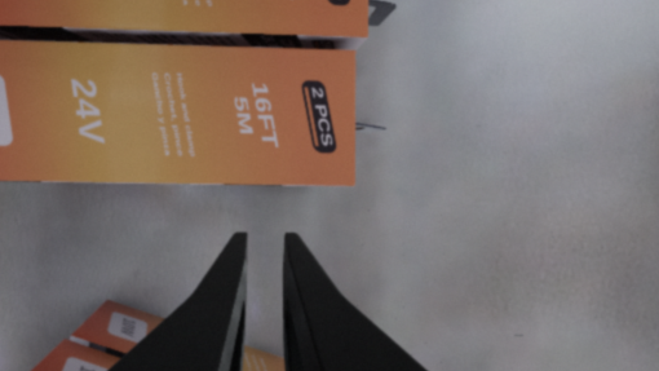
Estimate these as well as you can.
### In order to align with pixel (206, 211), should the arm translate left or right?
Left.

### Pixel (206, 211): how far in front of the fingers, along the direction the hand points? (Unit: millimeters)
139 millimeters.

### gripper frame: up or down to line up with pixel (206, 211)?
Down.

